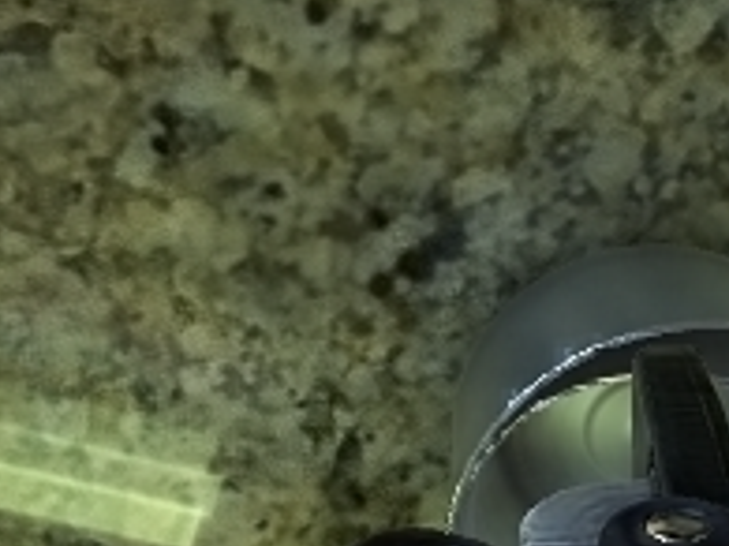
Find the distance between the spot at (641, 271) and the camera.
Close to 28.5 centimetres.
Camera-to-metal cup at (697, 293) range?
Looks like 27.2 centimetres.
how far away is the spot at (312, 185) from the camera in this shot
I'd estimate 29.5 centimetres.
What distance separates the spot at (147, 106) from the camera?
The spot at (147, 106) sits about 28.7 centimetres away.
